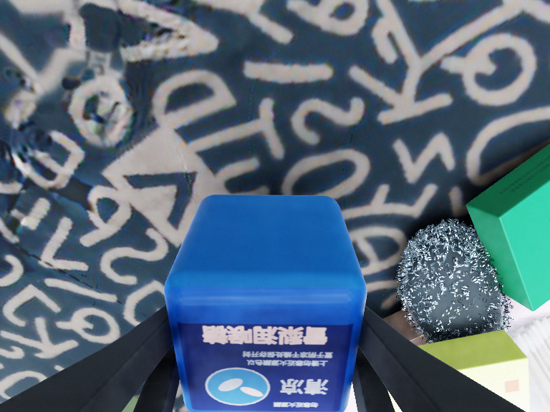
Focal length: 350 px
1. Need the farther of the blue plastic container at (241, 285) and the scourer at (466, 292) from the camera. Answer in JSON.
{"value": "scourer"}
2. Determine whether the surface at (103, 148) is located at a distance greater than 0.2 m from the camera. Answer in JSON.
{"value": false}
